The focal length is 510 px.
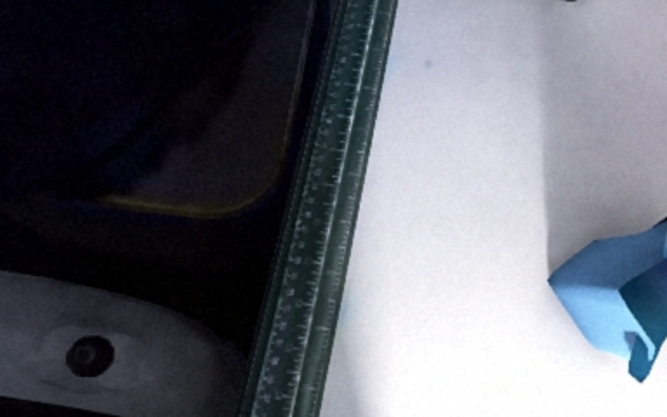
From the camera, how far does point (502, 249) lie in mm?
300

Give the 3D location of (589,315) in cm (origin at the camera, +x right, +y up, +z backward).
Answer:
(14.1, -5.8, -25.2)

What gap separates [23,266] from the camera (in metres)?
1.067

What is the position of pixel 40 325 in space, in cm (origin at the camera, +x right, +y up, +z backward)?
(-32.9, -14.2, -65.7)

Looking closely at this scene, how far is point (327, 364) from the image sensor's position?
278 mm

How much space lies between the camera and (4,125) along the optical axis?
47.2cm

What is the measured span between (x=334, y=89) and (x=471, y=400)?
8.63 inches

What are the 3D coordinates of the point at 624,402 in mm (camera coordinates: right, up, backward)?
(168, -112, -258)

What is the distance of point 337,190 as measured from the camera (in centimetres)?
32.3

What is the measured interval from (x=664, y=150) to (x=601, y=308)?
0.532 feet

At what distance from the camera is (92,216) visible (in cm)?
67.1

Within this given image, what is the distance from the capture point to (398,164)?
327 millimetres

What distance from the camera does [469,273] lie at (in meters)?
0.295

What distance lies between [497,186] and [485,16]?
0.140 meters

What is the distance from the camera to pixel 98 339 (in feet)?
2.045
